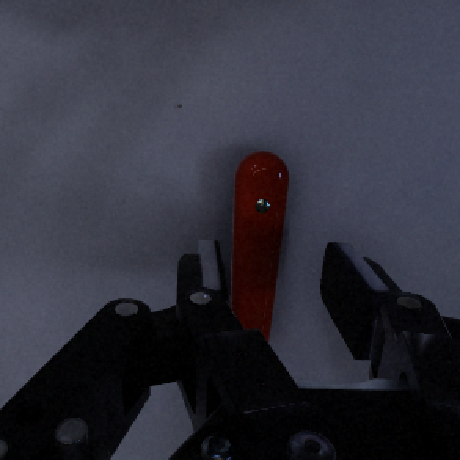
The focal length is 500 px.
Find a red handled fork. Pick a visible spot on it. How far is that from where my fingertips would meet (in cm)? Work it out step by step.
Where the fingertips would meet: at (268, 265), depth ≈ 17.0 cm
Red handled fork: at (258, 303), depth ≈ 17.5 cm
Ahead = object depth - fingertip depth = 17.5 - 17.0 = 0.5 cm
Right of the fingertips ≈ -0.3 cm
Down from the fingertips ≈ 1.4 cm
Total distance = sqrt(ahead^2 + right^2 + down^2) = sqrt(0.5^2 + (-0.3)^2 + 1.4^2) = 1.5 cm
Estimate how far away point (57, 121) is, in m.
0.166
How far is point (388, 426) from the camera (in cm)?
8.7
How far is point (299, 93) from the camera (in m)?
0.162
